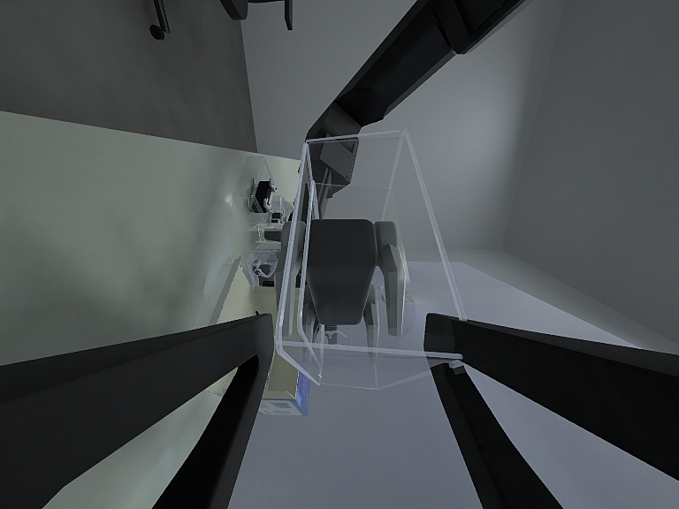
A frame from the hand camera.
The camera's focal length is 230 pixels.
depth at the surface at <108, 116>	95.9 centimetres
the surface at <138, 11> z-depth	109.1 centimetres
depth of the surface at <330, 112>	49.7 centimetres
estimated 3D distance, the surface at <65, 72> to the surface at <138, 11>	58.4 centimetres
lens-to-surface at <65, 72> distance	81.7 centimetres
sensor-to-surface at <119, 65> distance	100.6 centimetres
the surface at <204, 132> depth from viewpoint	158.7 centimetres
